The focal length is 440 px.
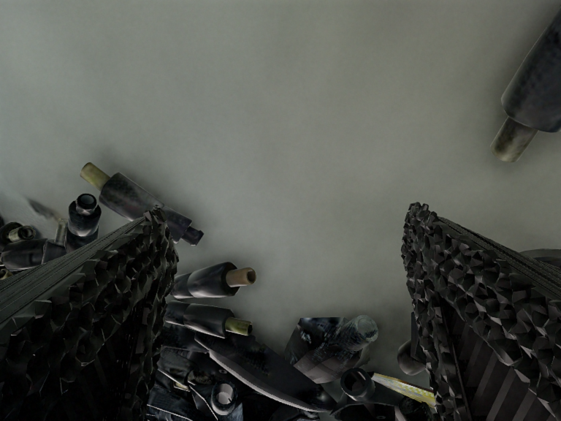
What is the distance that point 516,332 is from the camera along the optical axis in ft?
0.20

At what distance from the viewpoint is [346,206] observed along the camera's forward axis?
192mm

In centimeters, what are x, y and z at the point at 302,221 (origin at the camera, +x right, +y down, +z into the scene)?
(1.0, 0.5, 20.8)

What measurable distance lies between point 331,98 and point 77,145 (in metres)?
0.14

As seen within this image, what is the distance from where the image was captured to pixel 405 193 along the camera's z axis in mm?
177

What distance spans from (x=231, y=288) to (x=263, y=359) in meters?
0.06

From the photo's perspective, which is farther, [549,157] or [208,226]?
[208,226]

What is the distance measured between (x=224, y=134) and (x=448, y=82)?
0.09 metres

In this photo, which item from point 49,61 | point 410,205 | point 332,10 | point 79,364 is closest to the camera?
point 79,364

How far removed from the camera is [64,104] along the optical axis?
0.21 metres

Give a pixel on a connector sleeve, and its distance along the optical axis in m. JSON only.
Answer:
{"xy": [177, 310], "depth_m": 0.288}

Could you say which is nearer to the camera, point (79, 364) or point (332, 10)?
point (79, 364)

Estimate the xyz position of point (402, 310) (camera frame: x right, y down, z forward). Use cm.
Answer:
(6.2, 5.1, 22.4)

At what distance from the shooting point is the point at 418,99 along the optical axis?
5.89 inches

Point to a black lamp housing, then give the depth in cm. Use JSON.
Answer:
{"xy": [329, 348], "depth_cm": 23.7}

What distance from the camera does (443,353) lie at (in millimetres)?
86

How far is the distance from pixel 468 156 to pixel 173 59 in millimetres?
118

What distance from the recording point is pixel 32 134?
239mm

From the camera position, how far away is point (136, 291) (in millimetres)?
82
